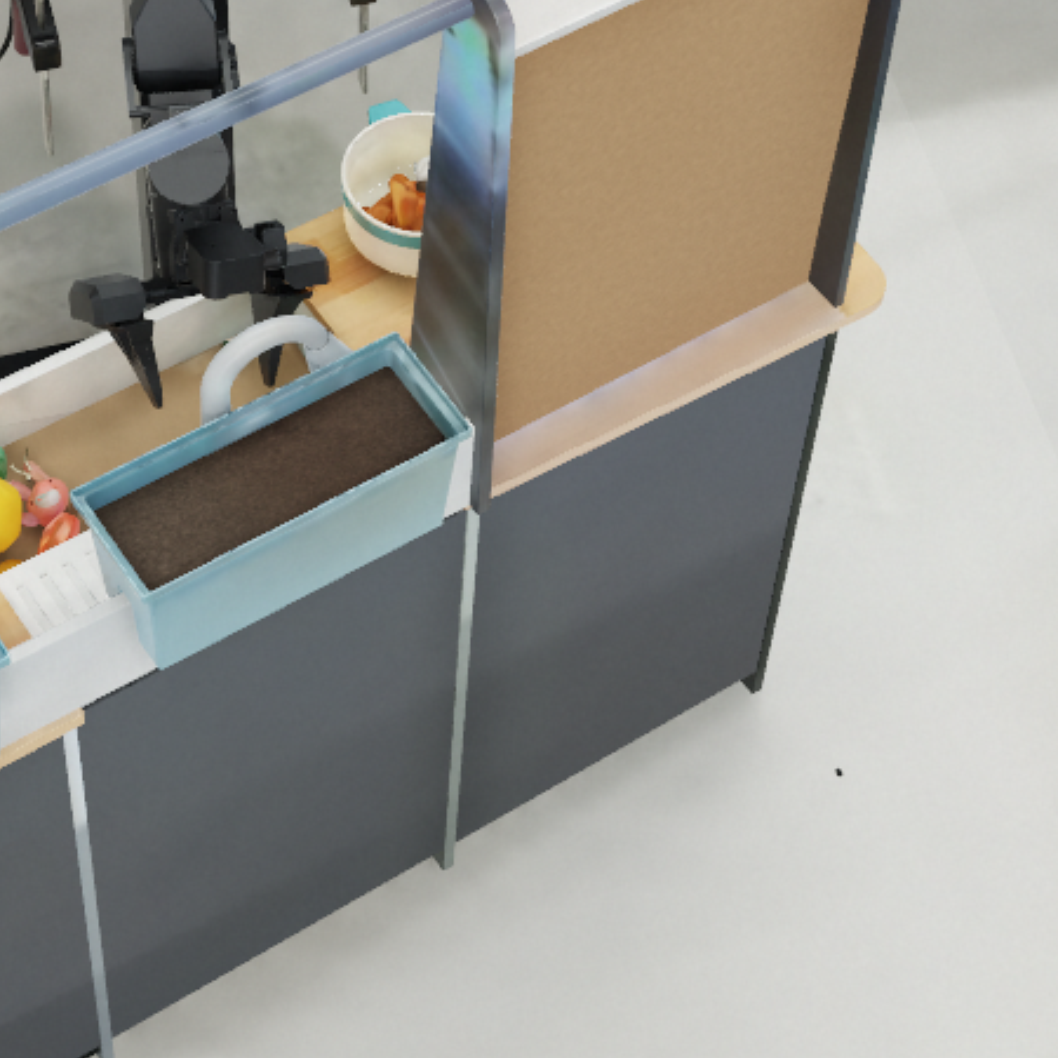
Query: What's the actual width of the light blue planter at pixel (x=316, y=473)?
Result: About 0.5 ft
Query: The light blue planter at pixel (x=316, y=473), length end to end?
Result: About 0.9 ft
